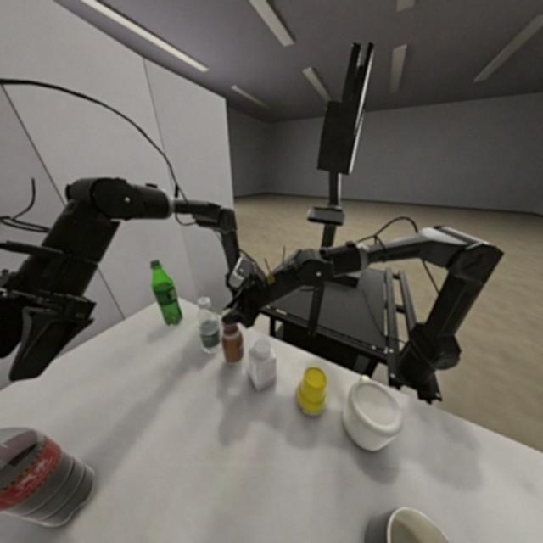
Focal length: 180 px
From where the picture was taken, the cola bottle @ (x=43, y=489) is about 23.0 cm away.
From where the picture was taken, the brown coffee bottle @ (x=231, y=352) is about 44.8 cm away.
From where the picture was taken, the clear water bottle @ (x=209, y=327) is about 47.6 cm away.
From where the picture was taken, the spot at pixel (x=324, y=322) is about 73.4 cm away.
From where the picture was taken, the white mug @ (x=367, y=428) is about 31.1 cm away.
From where the picture was taken, the white yogurt drink bottle @ (x=263, y=378) is about 42.4 cm away.
The green soda bottle @ (x=170, y=298) lies at roughly 56.1 cm from the camera.
The spot at pixel (x=427, y=379) lies at roughly 47.5 cm from the camera.
